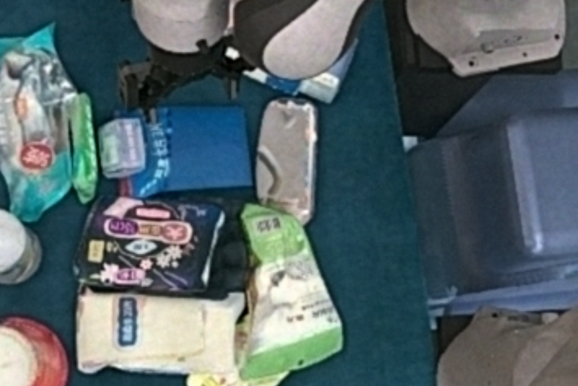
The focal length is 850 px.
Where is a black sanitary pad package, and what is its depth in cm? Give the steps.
Pixel: (157, 232)
Endpoints: (81, 237), (213, 249)
Apparent span = √((213 − 81)² + (249 − 237)²) = 133 px
Actual span ≈ 15.3 cm
Depth = focal length × actual span / apparent span = 850 × 15.3 / 133 = 97.8 cm
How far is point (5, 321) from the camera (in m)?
0.996
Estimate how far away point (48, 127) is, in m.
1.007
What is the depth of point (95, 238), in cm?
99.5
